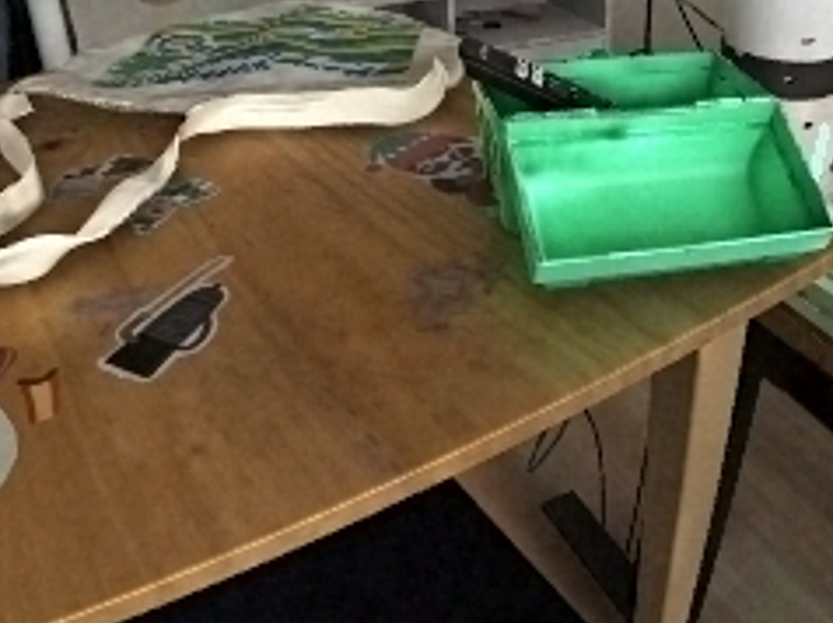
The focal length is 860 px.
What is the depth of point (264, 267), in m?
0.400
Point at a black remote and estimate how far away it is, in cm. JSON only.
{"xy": [505, 78], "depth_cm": 40.9}
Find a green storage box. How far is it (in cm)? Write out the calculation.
Location: (656, 155)
Opposite edges: (486, 180), (797, 141)
Apparent span = sqrt((797 - 486)**2 + (180 - 141)**2) = 313 px
Physical span ~ 15.4 cm
Depth = focal length * physical span / apparent span = 860 * 15.4 / 313 = 42.3 cm
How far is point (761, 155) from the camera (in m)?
0.395
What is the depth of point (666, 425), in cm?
45.5
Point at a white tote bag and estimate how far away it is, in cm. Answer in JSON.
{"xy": [278, 89], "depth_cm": 57.8}
